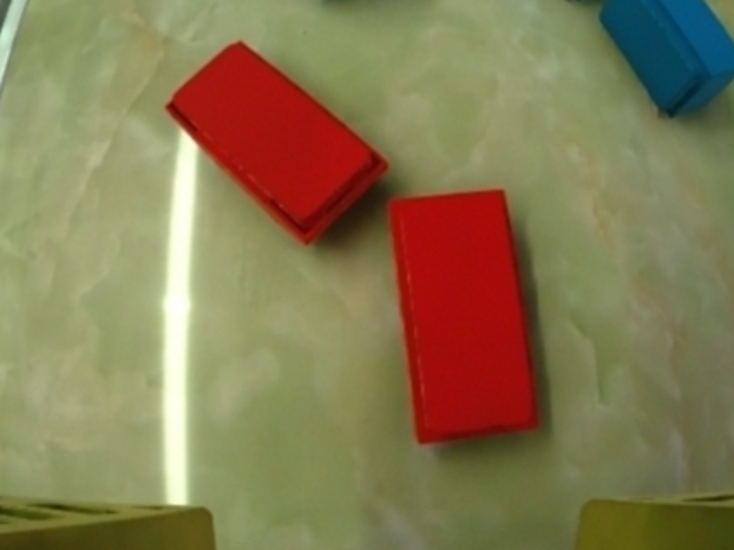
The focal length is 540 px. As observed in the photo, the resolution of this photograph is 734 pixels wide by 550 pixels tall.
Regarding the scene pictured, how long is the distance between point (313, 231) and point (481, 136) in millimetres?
65

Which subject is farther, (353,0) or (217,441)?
(353,0)

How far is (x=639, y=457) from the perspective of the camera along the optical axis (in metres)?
0.143

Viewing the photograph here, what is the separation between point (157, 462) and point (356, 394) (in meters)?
0.065

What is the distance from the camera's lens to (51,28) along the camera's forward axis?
18.4cm

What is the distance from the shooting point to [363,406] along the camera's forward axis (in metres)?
0.150

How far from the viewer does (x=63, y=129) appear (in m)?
0.173

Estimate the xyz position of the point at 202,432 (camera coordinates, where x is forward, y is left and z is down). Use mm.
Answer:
(150, 49, 46)

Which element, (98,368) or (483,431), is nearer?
(483,431)

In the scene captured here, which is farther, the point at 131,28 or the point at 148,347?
the point at 131,28

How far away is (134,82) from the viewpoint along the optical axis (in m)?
0.175

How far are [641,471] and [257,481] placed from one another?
0.117 metres

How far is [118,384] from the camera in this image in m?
0.153

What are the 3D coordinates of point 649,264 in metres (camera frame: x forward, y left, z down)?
(0.155, -0.089, -0.005)

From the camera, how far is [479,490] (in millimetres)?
143

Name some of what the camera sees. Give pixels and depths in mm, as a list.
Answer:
- blue toy brick (694, 51): 136 mm

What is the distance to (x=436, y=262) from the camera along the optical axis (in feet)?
0.434

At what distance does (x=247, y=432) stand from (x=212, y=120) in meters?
0.090
